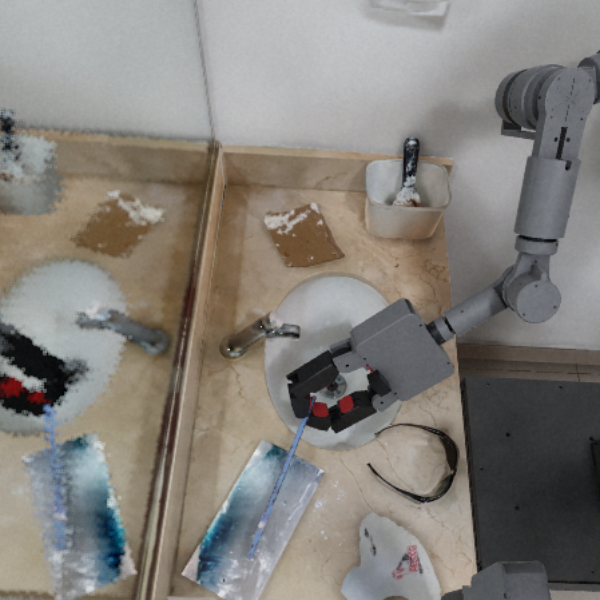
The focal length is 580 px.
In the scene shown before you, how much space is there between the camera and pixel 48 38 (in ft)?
1.624

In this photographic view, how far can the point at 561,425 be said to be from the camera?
1452mm

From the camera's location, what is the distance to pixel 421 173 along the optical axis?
4.285 feet

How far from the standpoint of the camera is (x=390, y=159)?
128.5 centimetres

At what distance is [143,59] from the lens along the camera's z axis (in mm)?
760

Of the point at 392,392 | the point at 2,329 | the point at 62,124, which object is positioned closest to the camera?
the point at 2,329

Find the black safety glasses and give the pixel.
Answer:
[452,455]

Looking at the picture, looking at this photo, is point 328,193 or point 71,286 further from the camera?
point 328,193

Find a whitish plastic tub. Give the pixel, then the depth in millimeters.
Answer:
[390,223], 1262 millimeters

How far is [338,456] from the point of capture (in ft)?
3.373

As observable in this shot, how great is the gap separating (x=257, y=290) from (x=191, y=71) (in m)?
0.418

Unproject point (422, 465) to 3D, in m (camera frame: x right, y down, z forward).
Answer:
(0.225, 0.303, 1.021)

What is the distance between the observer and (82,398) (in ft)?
1.866

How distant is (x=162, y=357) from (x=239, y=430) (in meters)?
0.245

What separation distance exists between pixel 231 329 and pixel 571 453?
918 mm

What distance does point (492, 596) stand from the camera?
56.4 centimetres

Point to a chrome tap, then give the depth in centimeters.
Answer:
[238,341], 110.7 centimeters

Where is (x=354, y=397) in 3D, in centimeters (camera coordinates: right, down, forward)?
(10.1, 17.9, 103.6)

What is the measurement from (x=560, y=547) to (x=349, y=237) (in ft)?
2.866

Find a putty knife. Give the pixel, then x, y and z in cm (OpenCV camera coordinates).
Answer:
[410, 169], at (23.9, -27.3, 127.3)

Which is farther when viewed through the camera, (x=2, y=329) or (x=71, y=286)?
(x=71, y=286)
